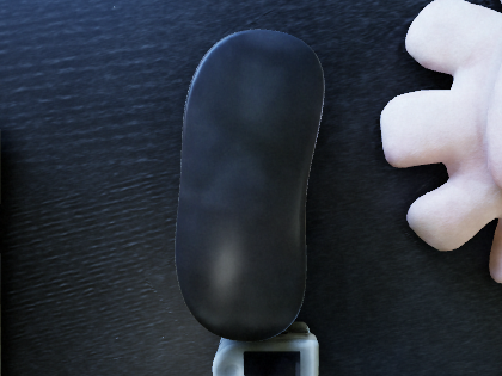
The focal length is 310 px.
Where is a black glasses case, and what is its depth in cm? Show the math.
Position in the image: (227, 183)
Opposite edges: (230, 339), (261, 29)
Span in the image = sqrt((261 - 230)^2 + (339 - 29)^2) = 312 px
Real span ≈ 16.2 cm
Depth = focal length * real span / span in the image = 310 * 16.2 / 312 = 16.1 cm
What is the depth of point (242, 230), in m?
0.158
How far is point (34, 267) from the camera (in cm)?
20.5
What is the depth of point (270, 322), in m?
0.167
